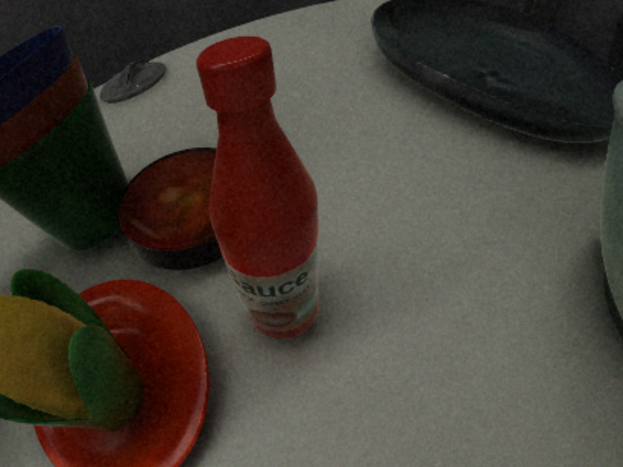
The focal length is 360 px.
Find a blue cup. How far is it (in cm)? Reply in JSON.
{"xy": [17, 84], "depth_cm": 9.7}
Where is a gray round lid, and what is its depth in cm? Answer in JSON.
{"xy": [146, 73], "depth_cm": 29.5}
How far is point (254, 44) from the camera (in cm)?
6.1
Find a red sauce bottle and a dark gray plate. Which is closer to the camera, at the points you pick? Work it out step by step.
Red sauce bottle: at (274, 224), depth ≈ 9.0 cm
Dark gray plate: at (566, 79), depth ≈ 23.6 cm
Comparison: 9.0 < 23.6
Answer: red sauce bottle
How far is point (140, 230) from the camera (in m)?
0.162
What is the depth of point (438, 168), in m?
0.190
